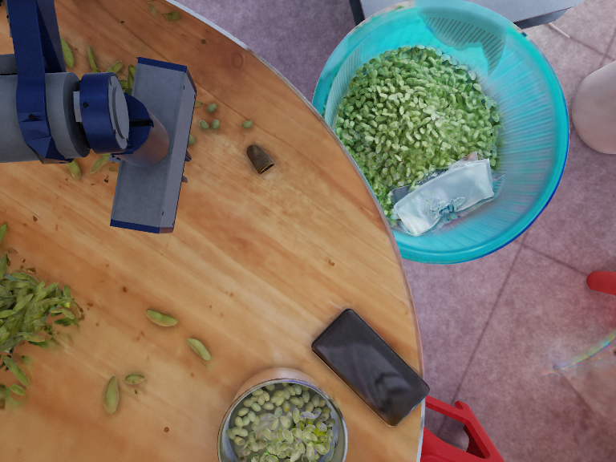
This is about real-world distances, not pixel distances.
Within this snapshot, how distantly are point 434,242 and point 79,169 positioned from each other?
1.874 feet

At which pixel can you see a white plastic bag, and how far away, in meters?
(475,174), 0.950 meters

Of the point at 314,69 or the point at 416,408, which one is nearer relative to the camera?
the point at 416,408

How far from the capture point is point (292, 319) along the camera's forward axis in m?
0.696

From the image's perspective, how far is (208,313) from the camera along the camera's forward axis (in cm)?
68.6

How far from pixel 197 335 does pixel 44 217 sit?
0.800 feet

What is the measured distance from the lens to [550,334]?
1509mm

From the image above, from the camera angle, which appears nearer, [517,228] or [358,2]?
[517,228]

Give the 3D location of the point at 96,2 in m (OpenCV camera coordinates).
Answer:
(-0.268, -0.290, 0.668)

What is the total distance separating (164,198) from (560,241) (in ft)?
4.396

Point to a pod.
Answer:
(110, 395)

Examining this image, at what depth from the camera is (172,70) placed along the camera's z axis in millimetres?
475

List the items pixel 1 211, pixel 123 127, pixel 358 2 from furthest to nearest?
pixel 358 2 → pixel 1 211 → pixel 123 127

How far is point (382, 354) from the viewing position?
69.7cm

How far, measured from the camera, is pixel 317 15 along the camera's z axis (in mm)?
1435

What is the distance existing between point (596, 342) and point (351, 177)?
1.194m

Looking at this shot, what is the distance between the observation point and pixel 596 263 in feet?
4.984

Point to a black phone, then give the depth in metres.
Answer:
[362, 366], 0.695 metres

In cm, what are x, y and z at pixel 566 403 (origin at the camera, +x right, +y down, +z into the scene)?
(74.4, 49.5, 151.6)

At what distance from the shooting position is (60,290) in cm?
66.7
